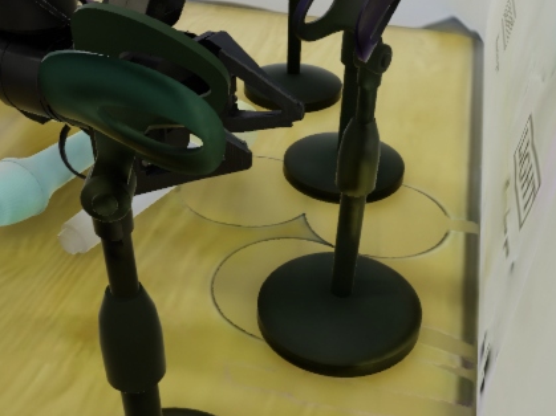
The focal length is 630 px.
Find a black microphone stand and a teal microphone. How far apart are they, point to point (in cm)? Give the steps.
Black microphone stand: pixel (319, 313), depth ≈ 42.0 cm
Teal microphone: pixel (20, 200), depth ≈ 48.7 cm
Offset across the image ≈ 24.3 cm
Depth offset = 48.7 − 42.0 = 6.7 cm
Total distance = √(offset across the image² + depth offset²) = √(24.3² + 6.7²) = 25.2 cm
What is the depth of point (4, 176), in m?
0.484
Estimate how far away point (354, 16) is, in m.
0.314
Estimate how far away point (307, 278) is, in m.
0.447
